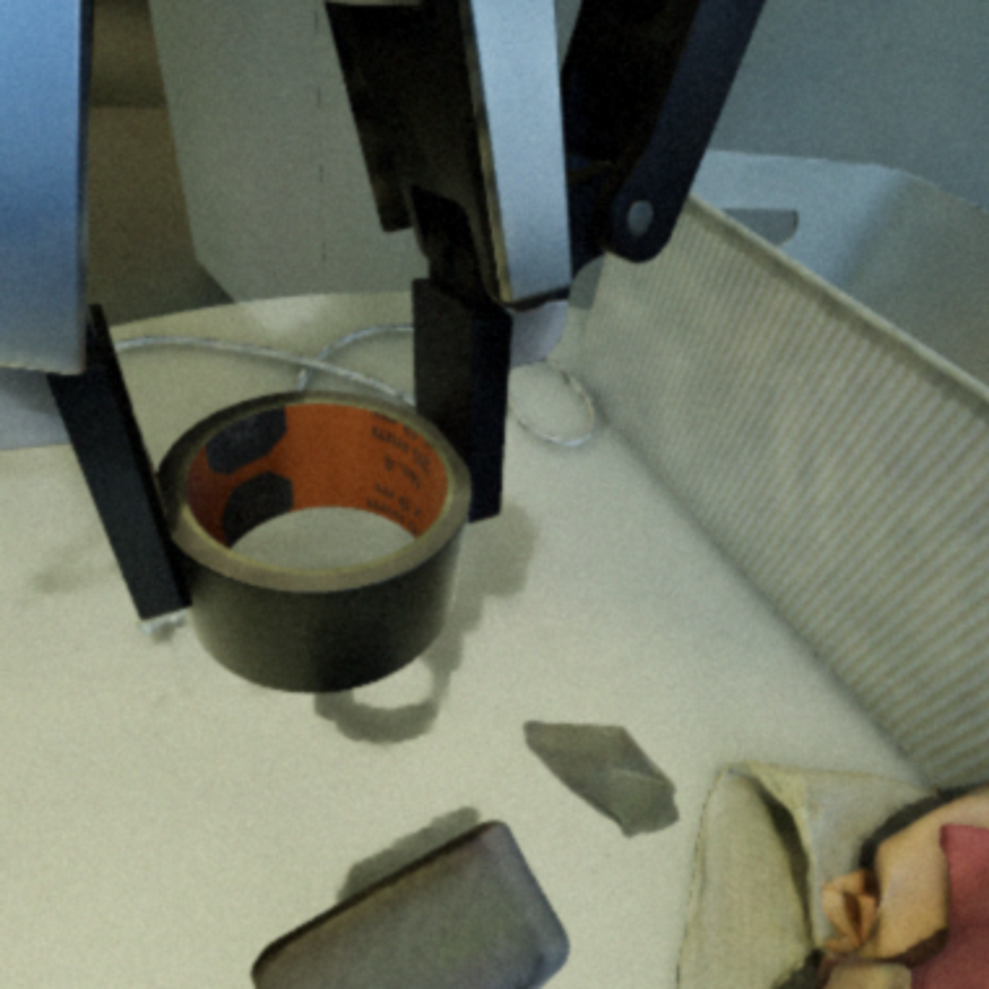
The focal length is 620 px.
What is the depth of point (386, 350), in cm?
44.9
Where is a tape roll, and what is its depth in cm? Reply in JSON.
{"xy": [248, 441], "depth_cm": 10.4}
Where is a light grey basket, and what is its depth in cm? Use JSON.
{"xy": [875, 477], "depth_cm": 27.6}
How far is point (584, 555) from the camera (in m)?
0.347
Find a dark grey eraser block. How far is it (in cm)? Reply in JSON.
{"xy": [352, 987], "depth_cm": 9.7}
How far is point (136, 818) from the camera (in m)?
0.216
